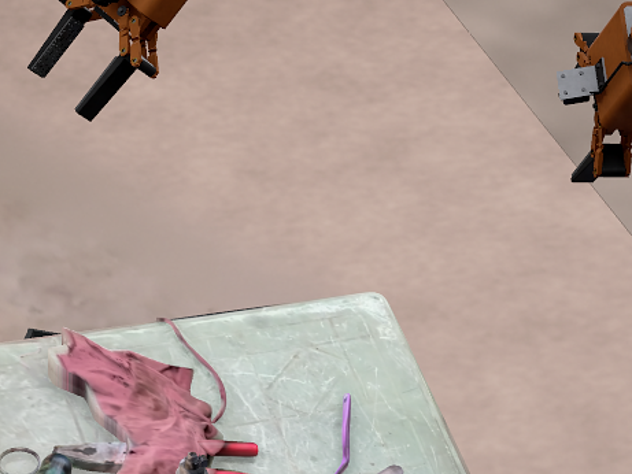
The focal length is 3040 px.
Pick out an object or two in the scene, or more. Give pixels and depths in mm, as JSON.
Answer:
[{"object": "purple toothbrush", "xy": [347, 403], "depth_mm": 3176}]

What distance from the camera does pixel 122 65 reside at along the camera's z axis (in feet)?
9.200

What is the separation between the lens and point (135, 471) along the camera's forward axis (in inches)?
120.02

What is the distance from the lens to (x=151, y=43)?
2823mm

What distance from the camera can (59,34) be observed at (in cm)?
285.9

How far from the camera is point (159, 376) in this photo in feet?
10.476

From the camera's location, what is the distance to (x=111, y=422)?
312.6 cm

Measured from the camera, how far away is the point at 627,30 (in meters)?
2.596

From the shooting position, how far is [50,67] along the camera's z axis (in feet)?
9.425
